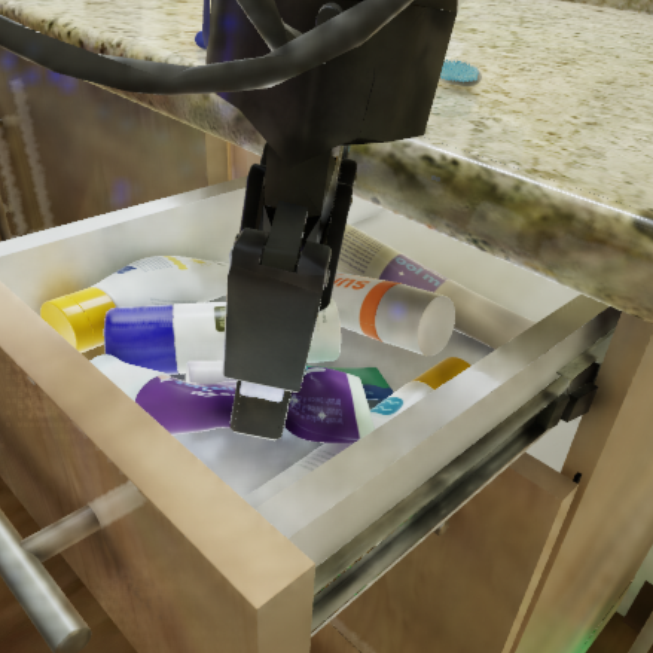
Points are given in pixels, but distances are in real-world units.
Q: How far apart, point to point, are point (531, 604) and point (259, 320)? Tell me briefly.
A: ~32.0 centimetres
Q: closer one? point (259, 320) / point (31, 213)
Answer in a sentence.
A: Point (259, 320) is closer to the camera.
Q: Could you estimate how far point (531, 604) is from the camera? Answer in a sentence.
A: I'd estimate 40.3 centimetres.
Q: Depth estimate for point (243, 262), please. Answer in a sentence.
A: The depth is 17.5 centimetres.
